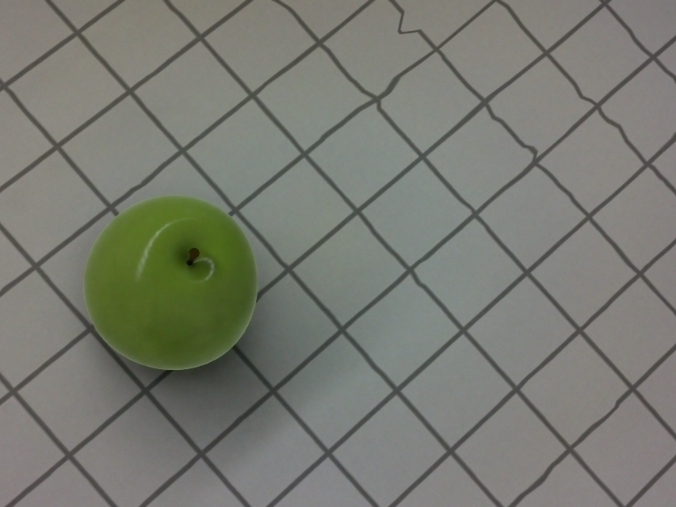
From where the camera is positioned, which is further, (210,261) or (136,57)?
(136,57)

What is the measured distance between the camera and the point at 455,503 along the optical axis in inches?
34.13

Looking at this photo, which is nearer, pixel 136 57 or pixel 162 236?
pixel 162 236

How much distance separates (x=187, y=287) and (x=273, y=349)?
92 mm

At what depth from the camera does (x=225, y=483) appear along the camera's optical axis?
0.84m

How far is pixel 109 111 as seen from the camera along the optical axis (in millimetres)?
881

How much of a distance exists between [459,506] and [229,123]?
220mm

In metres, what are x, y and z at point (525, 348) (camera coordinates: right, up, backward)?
(0.094, -0.047, -0.900)

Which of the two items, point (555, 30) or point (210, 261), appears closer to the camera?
point (210, 261)

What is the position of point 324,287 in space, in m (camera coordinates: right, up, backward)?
(-0.007, -0.017, -0.882)

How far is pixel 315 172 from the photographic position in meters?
0.90

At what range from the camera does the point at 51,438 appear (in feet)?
2.71

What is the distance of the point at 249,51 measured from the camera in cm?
90.9

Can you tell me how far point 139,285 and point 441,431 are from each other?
18.0 cm

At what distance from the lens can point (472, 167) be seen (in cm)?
92.1

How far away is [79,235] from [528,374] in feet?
0.76

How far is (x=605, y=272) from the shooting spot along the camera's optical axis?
0.92 meters

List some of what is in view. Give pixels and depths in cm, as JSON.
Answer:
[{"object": "green apple", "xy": [154, 264], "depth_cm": 78.6}]
